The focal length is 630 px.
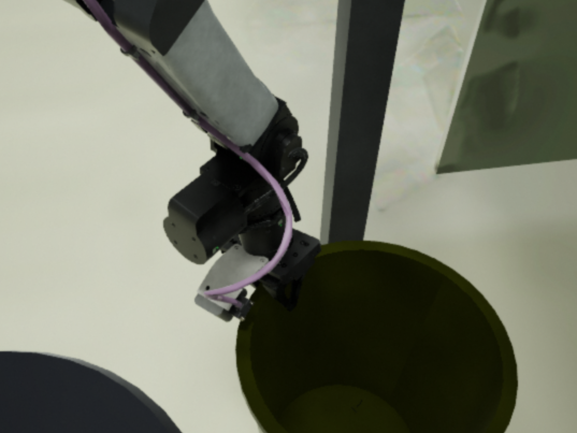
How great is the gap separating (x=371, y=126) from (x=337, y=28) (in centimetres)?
12.8

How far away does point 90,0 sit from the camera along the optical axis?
0.367 metres

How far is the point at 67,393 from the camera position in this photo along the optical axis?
0.519 metres

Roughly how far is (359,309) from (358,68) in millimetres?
318

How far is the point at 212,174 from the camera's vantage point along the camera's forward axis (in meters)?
0.589

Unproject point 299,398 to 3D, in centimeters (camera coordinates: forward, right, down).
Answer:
(93.2, 1.6, 27.2)

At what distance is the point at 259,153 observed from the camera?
553mm

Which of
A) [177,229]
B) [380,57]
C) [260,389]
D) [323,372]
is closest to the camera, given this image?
[177,229]

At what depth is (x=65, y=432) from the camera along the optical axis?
49.9 centimetres

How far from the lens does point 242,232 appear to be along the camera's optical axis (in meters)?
0.636

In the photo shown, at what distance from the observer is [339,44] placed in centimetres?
71.3

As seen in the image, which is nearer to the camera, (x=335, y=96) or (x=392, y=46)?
(x=392, y=46)

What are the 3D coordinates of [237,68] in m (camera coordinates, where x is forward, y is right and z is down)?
(0.478, -0.038, -0.112)

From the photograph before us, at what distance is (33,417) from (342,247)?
0.390m

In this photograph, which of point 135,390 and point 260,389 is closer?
point 135,390

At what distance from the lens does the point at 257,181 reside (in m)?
0.590

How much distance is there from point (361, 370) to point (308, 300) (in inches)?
7.61

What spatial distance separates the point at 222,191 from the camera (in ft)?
1.887

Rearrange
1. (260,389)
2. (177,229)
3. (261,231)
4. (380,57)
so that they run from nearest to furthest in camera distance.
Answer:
(177,229) → (261,231) → (380,57) → (260,389)

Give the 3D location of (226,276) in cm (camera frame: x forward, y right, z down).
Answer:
(66.5, -6.6, 6.4)

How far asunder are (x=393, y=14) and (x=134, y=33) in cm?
36.4

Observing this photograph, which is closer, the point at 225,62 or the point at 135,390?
the point at 225,62

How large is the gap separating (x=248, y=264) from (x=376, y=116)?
9.78 inches
